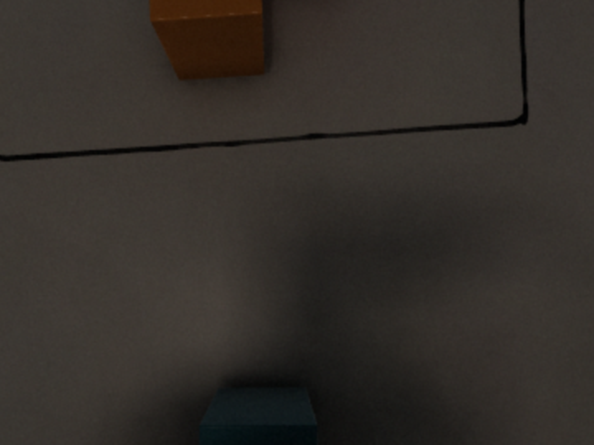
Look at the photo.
- Camera distance of the spot at column 315, row 284? [centimeters] Answer in JSON.
- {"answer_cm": 16.1}
- Length of the straight line joining the spot at column 579, row 261 and the spot at column 315, row 284? [centimeters] Answer in JSON.
- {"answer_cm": 11.8}
- Find the distance between the spot at column 487, row 48 and the spot at column 22, row 384. [centimeters] Answer in JSON.
- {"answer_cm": 26.3}
- Okay, the spot at column 487, row 48 versus the spot at column 22, row 384: which one's closer to the camera? Answer in JSON.
- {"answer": "spot at column 22, row 384"}
